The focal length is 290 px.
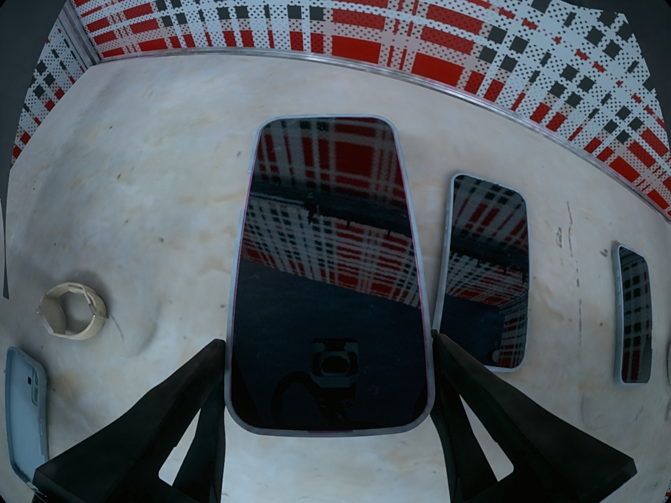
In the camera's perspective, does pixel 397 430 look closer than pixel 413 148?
Yes

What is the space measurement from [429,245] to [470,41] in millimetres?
281

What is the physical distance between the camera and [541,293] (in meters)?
0.190

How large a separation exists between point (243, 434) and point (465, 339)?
0.156 meters

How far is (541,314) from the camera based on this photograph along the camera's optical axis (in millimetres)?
184

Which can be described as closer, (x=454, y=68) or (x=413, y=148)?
(x=413, y=148)

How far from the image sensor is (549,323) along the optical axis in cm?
18.2

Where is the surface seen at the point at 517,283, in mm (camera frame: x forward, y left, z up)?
(180, -134, -23)

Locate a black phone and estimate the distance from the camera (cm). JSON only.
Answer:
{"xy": [350, 307], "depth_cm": 10.1}

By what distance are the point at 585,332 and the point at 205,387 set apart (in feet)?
0.931

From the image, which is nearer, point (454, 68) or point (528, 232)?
point (528, 232)

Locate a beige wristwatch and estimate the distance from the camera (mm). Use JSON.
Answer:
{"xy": [54, 317], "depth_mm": 148}

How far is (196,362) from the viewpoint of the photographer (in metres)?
0.077

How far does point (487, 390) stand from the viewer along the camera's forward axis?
64mm

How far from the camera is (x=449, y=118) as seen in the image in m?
0.251

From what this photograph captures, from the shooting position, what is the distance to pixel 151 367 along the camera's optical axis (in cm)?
16.0

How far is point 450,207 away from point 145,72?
0.416 metres

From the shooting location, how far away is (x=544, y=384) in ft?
0.539

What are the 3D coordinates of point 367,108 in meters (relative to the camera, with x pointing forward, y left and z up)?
(0.248, -0.031, 0.136)
